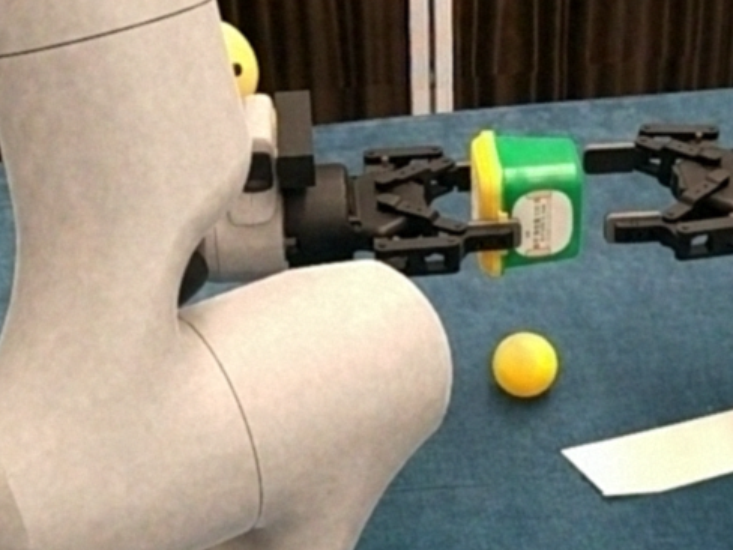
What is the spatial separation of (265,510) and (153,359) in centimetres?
9.8

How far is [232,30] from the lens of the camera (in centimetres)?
157.2

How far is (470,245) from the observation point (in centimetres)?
126.4

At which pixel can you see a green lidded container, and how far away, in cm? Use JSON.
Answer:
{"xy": [536, 167], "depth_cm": 126.7}

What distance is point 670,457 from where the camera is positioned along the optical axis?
1371 millimetres

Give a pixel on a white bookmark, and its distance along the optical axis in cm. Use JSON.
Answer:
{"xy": [679, 453], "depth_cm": 137.4}

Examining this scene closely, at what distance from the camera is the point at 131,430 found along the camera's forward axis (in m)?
0.79

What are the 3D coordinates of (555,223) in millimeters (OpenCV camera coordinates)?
(133, -37, 1282)

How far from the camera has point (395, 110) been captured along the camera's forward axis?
208.5cm

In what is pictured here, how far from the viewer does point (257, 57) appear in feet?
6.88

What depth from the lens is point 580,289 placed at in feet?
5.12

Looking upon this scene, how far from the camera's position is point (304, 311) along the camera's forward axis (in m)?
0.85

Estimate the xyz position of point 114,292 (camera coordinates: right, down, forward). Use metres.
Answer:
(-0.109, 0.008, 0.786)

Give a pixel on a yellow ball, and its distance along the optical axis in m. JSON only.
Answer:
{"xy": [520, 376], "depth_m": 1.409}
